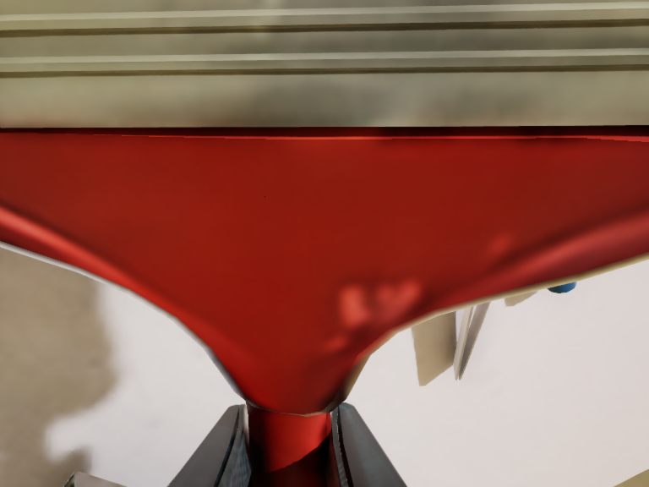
Measured from the camera, the closer of the spot at pixel (66, 254) and the spot at pixel (586, 348) is the spot at pixel (66, 254).
The metal tweezers at (461, 360) and the spot at pixel (36, 5) sit about 0.17 metres from each other.
The spot at pixel (184, 355) has a depth from the camera of 0.18 metres.
The direct distance between the spot at pixel (586, 348) and the spot at pixel (191, 313) works out to 0.17 metres.
